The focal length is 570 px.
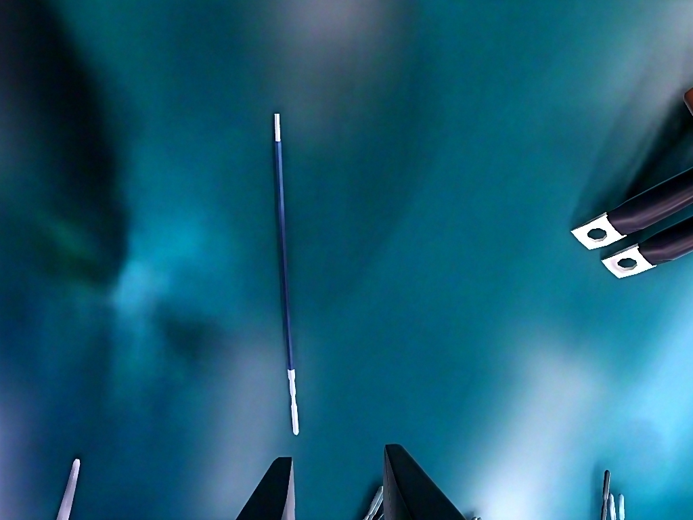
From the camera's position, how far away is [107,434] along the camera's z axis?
170mm

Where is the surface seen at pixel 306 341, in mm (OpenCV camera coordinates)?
(-11, 23, 162)

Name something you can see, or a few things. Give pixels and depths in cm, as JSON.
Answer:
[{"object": "connector", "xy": [662, 198], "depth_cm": 13.5}, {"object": "dark blue wire", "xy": [282, 240], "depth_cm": 14.7}]

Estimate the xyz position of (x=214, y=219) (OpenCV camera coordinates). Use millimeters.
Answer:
(-34, -10, 146)

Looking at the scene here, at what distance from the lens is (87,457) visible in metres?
0.173

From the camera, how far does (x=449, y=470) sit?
0.603 ft

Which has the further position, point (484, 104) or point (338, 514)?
point (338, 514)

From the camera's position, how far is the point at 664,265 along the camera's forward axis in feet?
0.521

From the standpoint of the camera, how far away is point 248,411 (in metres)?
0.170

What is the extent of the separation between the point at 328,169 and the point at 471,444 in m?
0.099

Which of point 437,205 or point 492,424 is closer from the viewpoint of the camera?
point 437,205

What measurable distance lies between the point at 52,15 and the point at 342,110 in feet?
0.219

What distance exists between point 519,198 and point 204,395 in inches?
4.11

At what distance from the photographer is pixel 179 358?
16.1 cm

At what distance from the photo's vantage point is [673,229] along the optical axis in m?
0.143

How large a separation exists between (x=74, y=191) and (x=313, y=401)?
0.087 meters

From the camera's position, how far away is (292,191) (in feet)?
0.472

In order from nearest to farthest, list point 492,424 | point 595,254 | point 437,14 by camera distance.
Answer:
point 437,14, point 595,254, point 492,424
